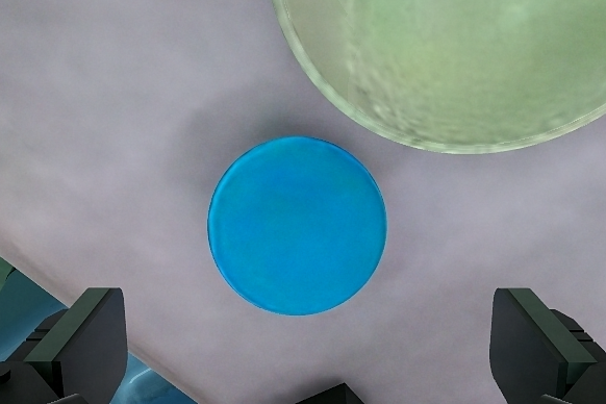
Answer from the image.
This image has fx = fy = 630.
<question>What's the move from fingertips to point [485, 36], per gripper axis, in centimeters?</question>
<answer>5.8 centimetres to the right / 6.6 centimetres up / 7.0 centimetres forward</answer>
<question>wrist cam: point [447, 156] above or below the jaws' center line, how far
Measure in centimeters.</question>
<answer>2.0 centimetres up</answer>
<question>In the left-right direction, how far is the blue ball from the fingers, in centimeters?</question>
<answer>0.4 centimetres to the right</answer>
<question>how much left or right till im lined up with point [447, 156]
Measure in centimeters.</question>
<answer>5.6 centimetres to the right</answer>
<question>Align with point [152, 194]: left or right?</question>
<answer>left</answer>
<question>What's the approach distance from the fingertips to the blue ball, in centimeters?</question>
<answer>4.7 centimetres</answer>
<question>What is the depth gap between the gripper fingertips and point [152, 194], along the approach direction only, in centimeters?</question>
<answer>11.1 centimetres</answer>
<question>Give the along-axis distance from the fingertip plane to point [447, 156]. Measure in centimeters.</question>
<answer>10.8 centimetres</answer>
